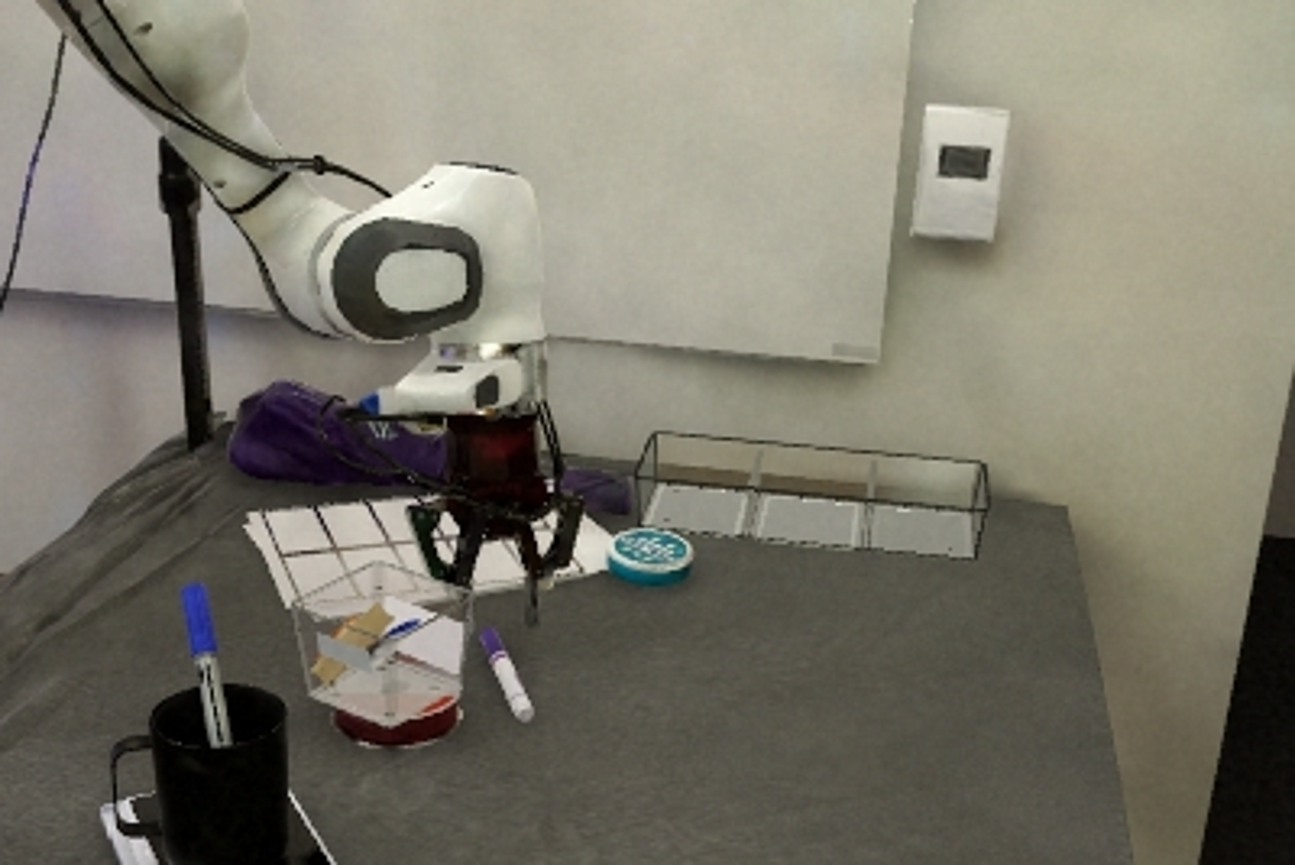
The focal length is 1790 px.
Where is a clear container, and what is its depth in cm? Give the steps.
Pixel: (432, 665)
Opposite edges: (291, 612), (462, 670)
Size in pixels = √((462 - 291)² + (670 - 612)²) = 181 px
Actual size ≈ 13.5 cm
Depth = focal length × actual size / size in pixels = 1790 × 13.5 / 181 = 133.5 cm
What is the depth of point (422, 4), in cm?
173.8
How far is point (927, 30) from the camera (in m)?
1.672
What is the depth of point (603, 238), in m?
1.796
